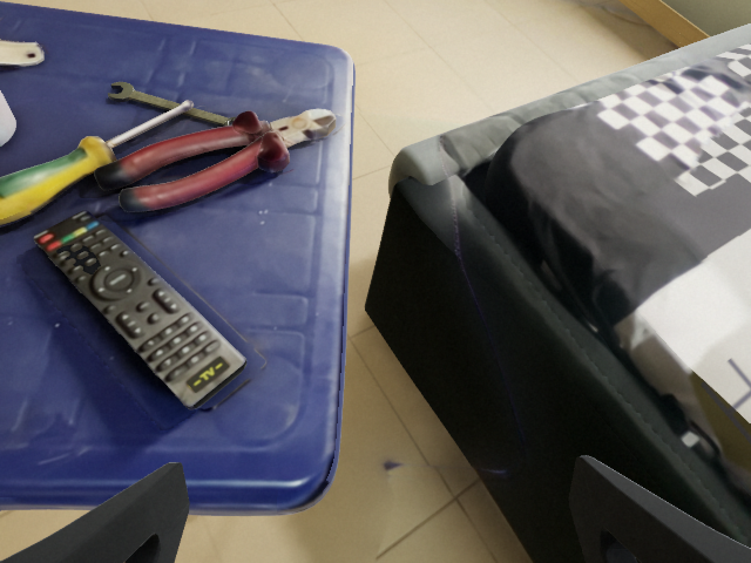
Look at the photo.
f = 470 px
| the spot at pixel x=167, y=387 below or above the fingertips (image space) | Above |
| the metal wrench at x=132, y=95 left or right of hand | Left |
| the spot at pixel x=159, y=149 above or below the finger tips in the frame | Above |
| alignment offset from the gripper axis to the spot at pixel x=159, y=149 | 172mm to the left; 46mm up |
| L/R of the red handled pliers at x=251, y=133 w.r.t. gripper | Left |
